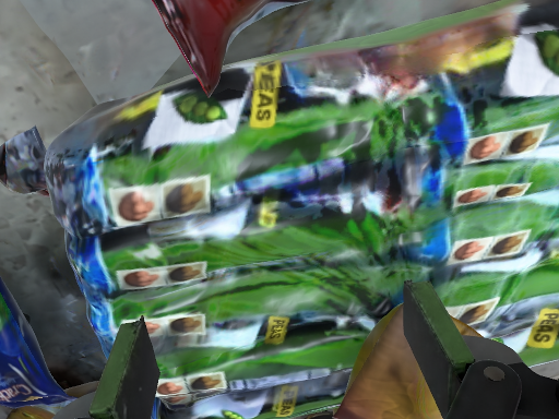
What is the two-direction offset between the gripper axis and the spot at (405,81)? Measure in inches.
2.7 inches to the right, 2.4 inches up
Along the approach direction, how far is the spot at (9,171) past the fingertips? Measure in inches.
about 4.6 inches
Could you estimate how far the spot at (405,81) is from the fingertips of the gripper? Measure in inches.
about 5.0 inches
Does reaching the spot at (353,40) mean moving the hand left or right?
right
